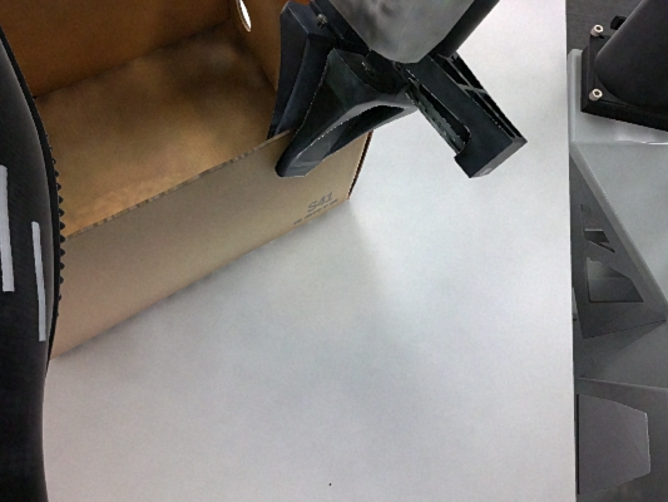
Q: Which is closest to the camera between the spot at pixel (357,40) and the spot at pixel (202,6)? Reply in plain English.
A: In this photo, of the spot at pixel (357,40) and the spot at pixel (202,6), the one closer to the camera is the spot at pixel (357,40).
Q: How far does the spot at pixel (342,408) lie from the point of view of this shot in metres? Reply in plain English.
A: The depth of the spot at pixel (342,408) is 0.272 m.
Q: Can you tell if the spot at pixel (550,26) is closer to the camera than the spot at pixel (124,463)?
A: no
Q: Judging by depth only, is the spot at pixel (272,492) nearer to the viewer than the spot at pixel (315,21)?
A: no
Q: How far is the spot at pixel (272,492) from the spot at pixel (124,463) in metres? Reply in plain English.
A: The 3D distance between the spot at pixel (272,492) and the spot at pixel (124,463) comes to 0.092 m.
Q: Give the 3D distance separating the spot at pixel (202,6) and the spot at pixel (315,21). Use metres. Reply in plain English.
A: The segment joining the spot at pixel (202,6) and the spot at pixel (315,21) has a length of 0.235 m.
